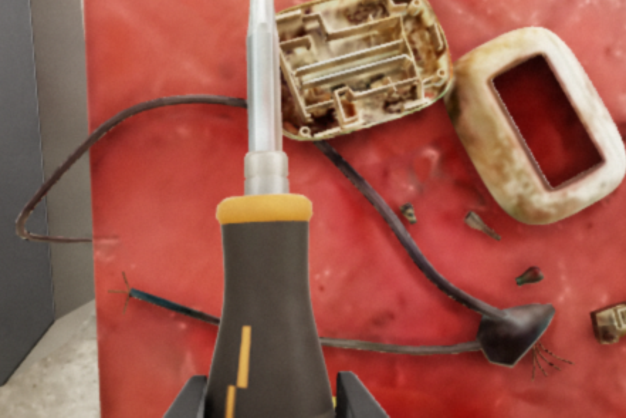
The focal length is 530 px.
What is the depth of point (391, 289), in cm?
22.9
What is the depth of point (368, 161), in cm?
23.6
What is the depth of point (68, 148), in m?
0.699
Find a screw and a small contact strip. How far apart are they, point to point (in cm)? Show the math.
Screw: pixel (471, 221), depth ≈ 22.8 cm
Small contact strip: pixel (611, 329), depth ≈ 22.6 cm
Offset in the image plane ≈ 7.5 cm
Depth offset = 22.8 - 22.6 = 0.2 cm
Distance = √(offset in the image plane² + depth offset²) = √(7.5² + 0.2²) = 7.5 cm
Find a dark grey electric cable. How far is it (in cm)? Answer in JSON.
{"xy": [508, 343], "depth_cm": 22.0}
